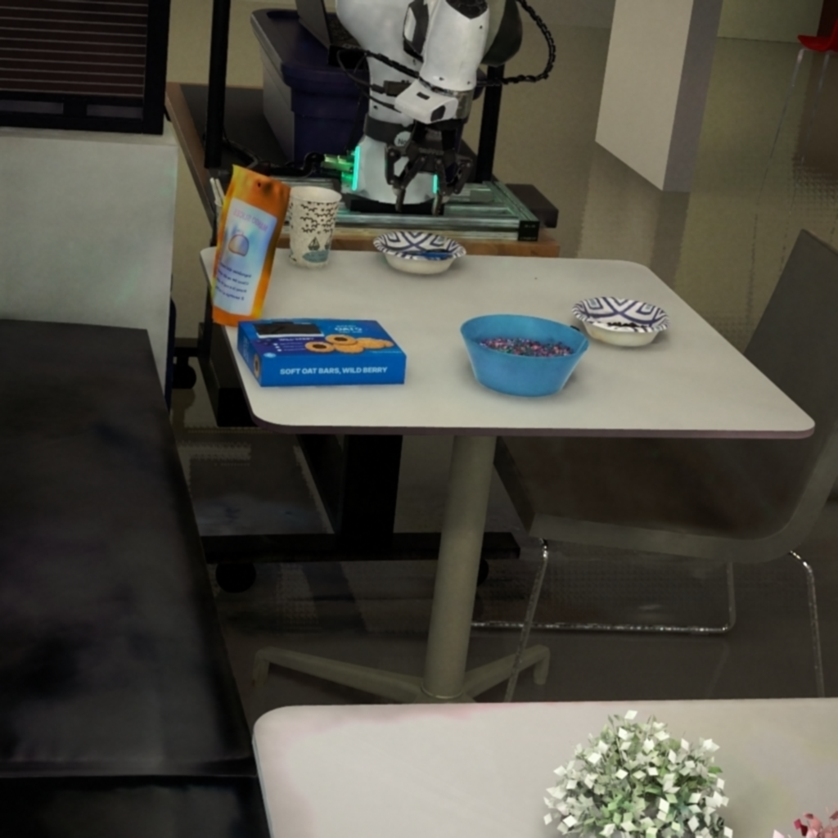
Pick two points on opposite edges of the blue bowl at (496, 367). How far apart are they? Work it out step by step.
Real size ≈ 15.0 cm
Edges: (466, 349), (578, 362)
Size in the image = √((578 − 466)² + (362 − 349)²) = 113 px
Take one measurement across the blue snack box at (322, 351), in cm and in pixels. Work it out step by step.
Real size ≈ 21.9 cm
Edges: (239, 353), (402, 350)
Size in the image = √((402 − 239)² + (353 − 350)²) = 163 px
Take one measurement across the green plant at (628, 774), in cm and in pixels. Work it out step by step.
Real size ≈ 12.4 cm
Edges: (558, 774), (716, 774)
Size in the image = 716 − 558 = 158 px
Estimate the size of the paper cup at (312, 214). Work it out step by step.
Real size ≈ 13.6 cm
Edges: (305, 267), (317, 186)
Size in the image = √((317 − 305)² + (267 − 186)²) = 82 px
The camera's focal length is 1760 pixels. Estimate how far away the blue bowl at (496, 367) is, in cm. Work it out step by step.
Depth = focal length × real size / size in the image = 1760 × 15.0 / 113 = 233.6 cm
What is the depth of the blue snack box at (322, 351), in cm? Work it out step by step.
Depth = focal length × real size / size in the image = 1760 × 21.9 / 163 = 236.5 cm
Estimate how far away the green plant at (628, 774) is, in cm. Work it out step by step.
Depth = focal length × real size / size in the image = 1760 × 12.4 / 158 = 138.1 cm
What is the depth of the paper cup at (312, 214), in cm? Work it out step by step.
Depth = focal length × real size / size in the image = 1760 × 13.6 / 82 = 291.9 cm
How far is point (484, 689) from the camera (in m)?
2.919
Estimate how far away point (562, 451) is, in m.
2.980
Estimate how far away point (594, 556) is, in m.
3.667
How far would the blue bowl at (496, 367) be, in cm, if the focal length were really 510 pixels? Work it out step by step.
Depth = focal length × real size / size in the image = 510 × 15.0 / 113 = 67.7 cm
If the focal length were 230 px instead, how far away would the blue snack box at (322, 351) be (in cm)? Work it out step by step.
Depth = focal length × real size / size in the image = 230 × 21.9 / 163 = 30.9 cm
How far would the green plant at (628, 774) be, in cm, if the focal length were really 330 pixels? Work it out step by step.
Depth = focal length × real size / size in the image = 330 × 12.4 / 158 = 25.9 cm
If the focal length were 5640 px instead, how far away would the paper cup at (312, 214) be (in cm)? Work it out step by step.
Depth = focal length × real size / size in the image = 5640 × 13.6 / 82 = 935.4 cm
